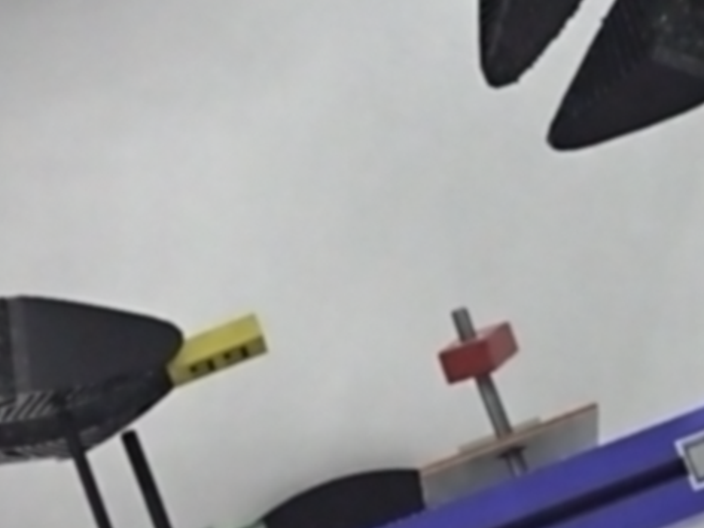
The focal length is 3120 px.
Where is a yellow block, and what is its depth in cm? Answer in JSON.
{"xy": [206, 348], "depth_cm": 86.6}
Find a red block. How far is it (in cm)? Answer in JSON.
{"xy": [485, 353], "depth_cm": 88.9}
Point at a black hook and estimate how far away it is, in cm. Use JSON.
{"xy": [94, 490], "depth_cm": 85.8}
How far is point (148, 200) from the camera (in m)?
1.05
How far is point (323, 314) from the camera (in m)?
1.05
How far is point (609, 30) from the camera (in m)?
0.81
